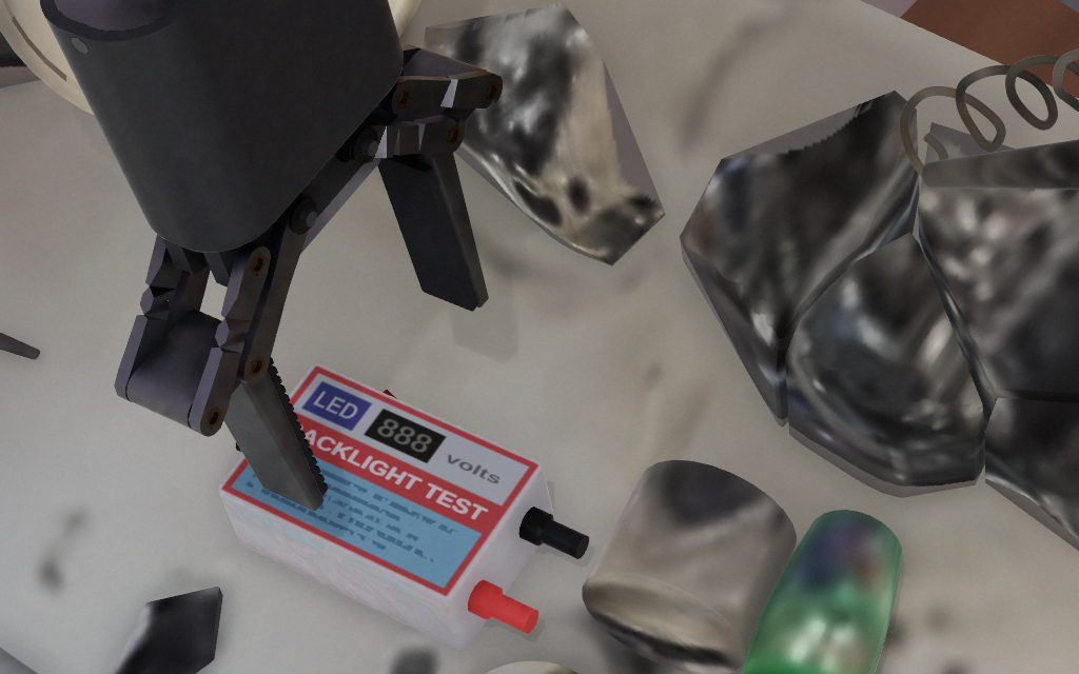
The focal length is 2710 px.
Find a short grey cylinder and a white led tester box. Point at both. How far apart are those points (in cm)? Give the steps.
Short grey cylinder: at (675, 526), depth ≈ 80.0 cm
White led tester box: at (443, 557), depth ≈ 82.8 cm
Difference in the image plane ≈ 7.1 cm
Depth difference = 82.8 - 80.0 = 2.8 cm
Distance = √(difference in the image plane² + depth difference²) = √(7.1² + 2.8²) = 7.6 cm
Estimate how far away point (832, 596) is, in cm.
79.4
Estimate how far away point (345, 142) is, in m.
0.74
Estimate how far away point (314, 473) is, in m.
0.79
